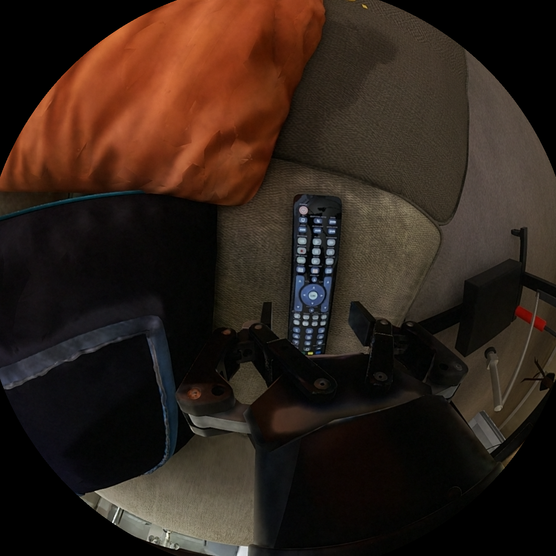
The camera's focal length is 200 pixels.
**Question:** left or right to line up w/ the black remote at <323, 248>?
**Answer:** I'm going with right.

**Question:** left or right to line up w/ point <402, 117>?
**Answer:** I'm going with right.

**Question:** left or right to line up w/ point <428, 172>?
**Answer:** I'm going with right.

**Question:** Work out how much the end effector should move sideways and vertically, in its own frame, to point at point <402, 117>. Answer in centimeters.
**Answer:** It's 12.2 cm to the right and 21.2 cm up.

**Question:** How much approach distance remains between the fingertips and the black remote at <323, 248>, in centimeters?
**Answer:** Estimated 3.6 cm.

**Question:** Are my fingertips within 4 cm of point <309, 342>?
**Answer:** no

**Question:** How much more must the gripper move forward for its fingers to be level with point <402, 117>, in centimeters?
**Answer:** Point <402, 117>: 5.0 cm.

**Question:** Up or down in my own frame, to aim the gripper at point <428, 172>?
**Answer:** For pointing at point <428, 172>, the required vertical shift in the end effector's frame is up.

